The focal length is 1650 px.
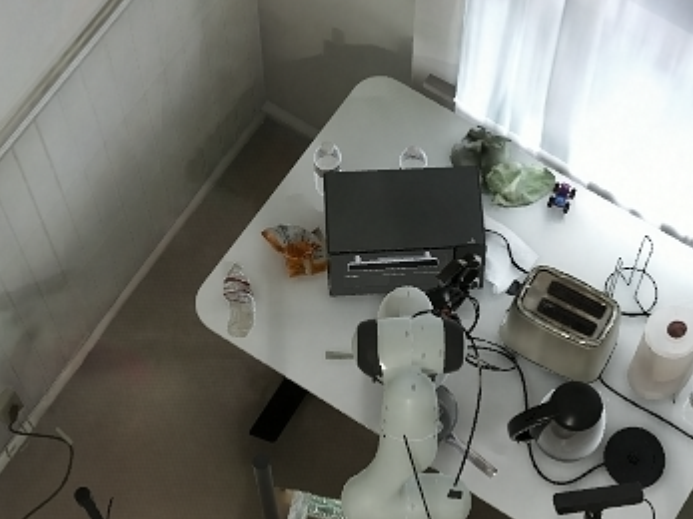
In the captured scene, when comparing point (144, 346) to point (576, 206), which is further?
point (144, 346)

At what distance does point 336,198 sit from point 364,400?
1.514 ft

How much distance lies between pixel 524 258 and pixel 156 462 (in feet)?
4.023

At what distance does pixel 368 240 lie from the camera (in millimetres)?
3683

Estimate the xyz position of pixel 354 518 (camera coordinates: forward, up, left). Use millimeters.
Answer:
(3220, -506, -16)

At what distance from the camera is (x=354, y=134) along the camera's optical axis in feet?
13.229

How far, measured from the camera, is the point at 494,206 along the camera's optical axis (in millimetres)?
3946

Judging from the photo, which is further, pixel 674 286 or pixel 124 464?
pixel 124 464

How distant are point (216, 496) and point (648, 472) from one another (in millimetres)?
1290

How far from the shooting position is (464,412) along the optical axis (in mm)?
3727

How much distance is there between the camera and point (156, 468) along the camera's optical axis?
14.619 ft

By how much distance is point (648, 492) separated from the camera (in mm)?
3644

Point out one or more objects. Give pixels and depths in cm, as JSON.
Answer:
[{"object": "kettle", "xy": [578, 406], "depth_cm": 350.8}, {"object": "orange bag", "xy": [296, 242], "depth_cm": 383.3}, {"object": "paper towel roll", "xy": [670, 370], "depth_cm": 354.1}, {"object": "toaster", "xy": [572, 328], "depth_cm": 370.7}]

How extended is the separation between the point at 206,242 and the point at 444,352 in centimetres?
174.0

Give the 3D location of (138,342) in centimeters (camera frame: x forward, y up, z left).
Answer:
(461.1, -23.1, 57.7)

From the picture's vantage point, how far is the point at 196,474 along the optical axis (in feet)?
14.592

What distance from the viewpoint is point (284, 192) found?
396.7cm

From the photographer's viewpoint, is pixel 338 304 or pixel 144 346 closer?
pixel 338 304
